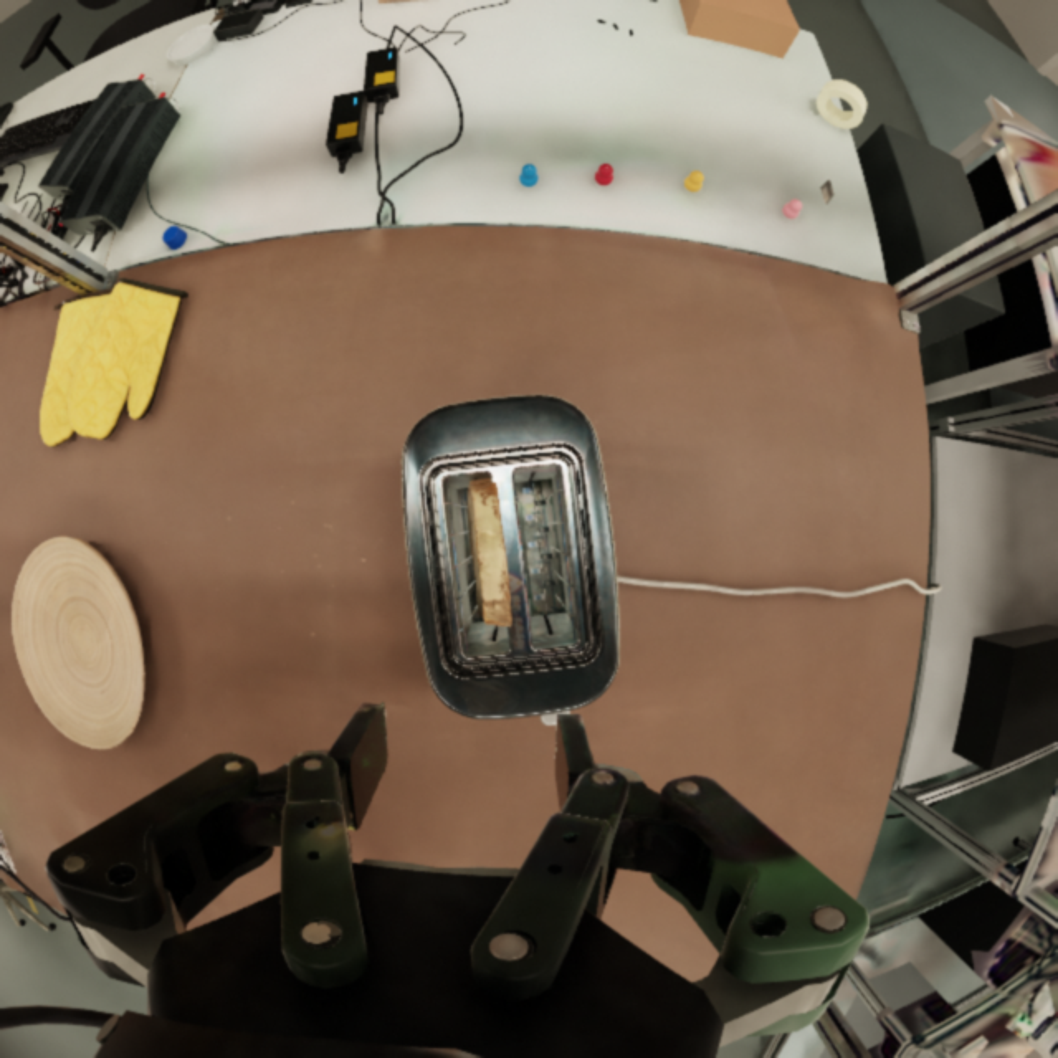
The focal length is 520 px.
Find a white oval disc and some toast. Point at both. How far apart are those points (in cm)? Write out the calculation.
White oval disc: at (182, 50), depth ≈ 52.6 cm
Toast: at (480, 541), depth ≈ 34.8 cm
Difference in the image plane ≈ 110.5 cm
Depth difference = 52.6 - 34.8 = 17.8 cm
Total distance = sqrt(difference in the image plane^2 + depth difference^2) = sqrt(110.5^2 + 17.8^2) = 111.9 cm
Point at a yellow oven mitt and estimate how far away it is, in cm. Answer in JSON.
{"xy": [96, 402], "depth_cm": 52.1}
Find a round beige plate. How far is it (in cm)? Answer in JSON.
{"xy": [80, 635], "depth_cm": 53.6}
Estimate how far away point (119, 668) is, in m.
0.533
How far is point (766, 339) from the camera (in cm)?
57.4
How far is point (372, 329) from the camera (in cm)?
56.0
